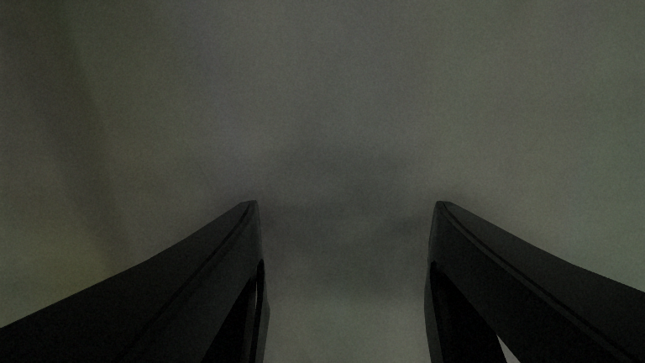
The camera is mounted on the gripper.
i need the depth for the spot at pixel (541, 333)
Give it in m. 0.046 m
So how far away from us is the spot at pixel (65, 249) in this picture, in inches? 4.7 in
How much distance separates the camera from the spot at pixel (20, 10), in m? 0.100 m
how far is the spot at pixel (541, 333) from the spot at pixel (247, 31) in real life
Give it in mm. 73 mm
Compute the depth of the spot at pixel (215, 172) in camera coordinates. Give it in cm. 10.1 cm
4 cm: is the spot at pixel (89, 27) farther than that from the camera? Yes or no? Yes
